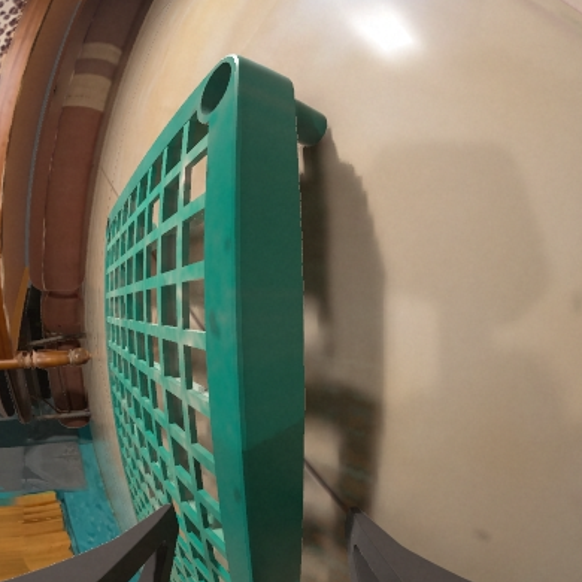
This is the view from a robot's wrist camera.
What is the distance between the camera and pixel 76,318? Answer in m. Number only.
0.927
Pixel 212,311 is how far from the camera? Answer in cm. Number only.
7.6
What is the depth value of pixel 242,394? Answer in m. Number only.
0.068
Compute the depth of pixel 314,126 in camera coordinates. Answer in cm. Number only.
10.1
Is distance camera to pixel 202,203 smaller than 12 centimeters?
yes
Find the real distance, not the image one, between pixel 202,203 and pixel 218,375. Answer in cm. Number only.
4.8
